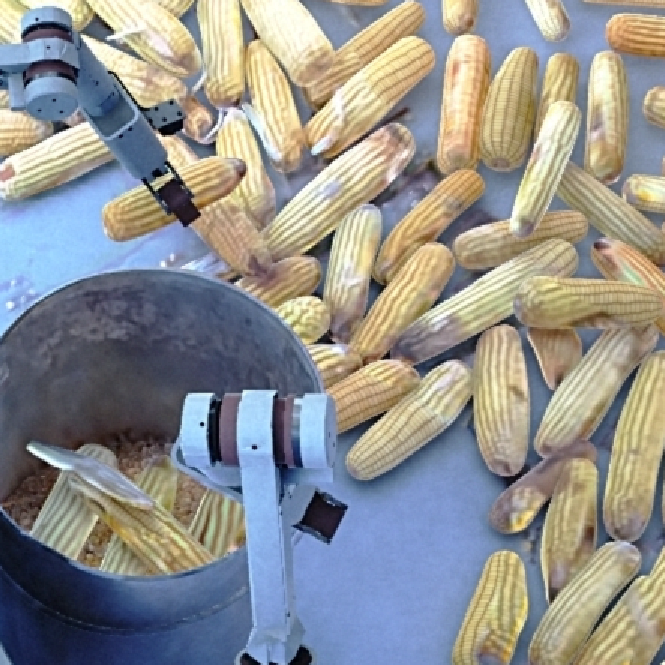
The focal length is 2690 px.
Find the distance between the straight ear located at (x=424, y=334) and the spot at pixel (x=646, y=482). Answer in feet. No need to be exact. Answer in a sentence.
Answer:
The distance separating the straight ear located at (x=424, y=334) and the spot at pixel (x=646, y=482) is roughly 1 foot.
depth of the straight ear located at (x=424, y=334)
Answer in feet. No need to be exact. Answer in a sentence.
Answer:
The straight ear located at (x=424, y=334) is at a depth of 9 feet.
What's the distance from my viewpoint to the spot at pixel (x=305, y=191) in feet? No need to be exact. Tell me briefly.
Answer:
The depth of the spot at pixel (x=305, y=191) is 9 feet.
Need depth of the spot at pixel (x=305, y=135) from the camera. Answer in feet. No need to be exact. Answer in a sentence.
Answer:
The spot at pixel (x=305, y=135) appears at a camera distance of 9 feet.
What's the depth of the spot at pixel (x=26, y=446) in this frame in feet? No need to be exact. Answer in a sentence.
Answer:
Measured from the camera, the spot at pixel (x=26, y=446) is 8 feet away.
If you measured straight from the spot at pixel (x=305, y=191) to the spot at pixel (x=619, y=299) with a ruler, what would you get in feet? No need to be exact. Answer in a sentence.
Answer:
Measured point to point, the spot at pixel (x=305, y=191) and the spot at pixel (x=619, y=299) are 1 foot apart.
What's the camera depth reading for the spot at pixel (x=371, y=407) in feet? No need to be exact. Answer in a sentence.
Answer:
The distance between the camera and the spot at pixel (x=371, y=407) comes out to 9 feet.
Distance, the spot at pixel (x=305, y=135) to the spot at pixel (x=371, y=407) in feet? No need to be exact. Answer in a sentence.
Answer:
The spot at pixel (x=371, y=407) lies at a distance from the spot at pixel (x=305, y=135) of about 1 foot.
